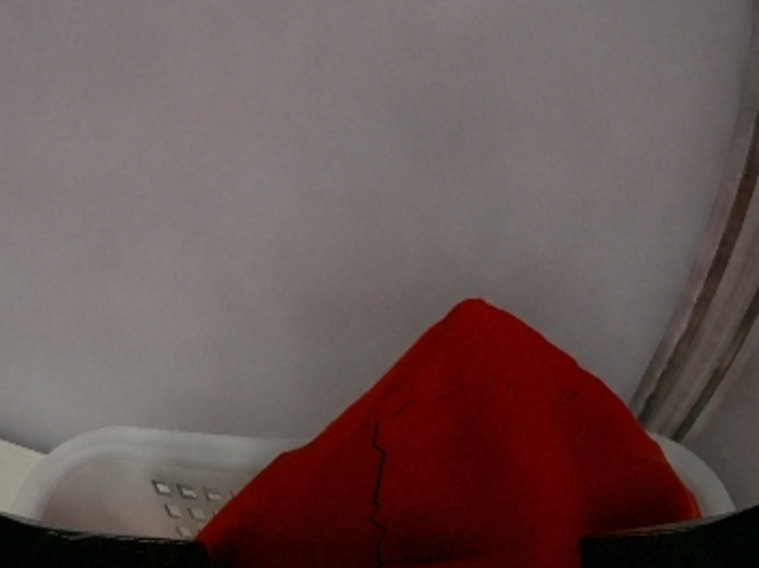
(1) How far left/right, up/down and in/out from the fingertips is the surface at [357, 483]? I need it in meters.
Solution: 0.003 m to the left, 0.012 m up and 0.009 m forward
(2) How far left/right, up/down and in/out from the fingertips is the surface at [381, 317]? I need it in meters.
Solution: 0.004 m to the right, 0.035 m up and 0.083 m forward
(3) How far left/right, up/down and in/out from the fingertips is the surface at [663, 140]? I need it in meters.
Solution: 0.098 m to the right, 0.104 m up and 0.046 m forward
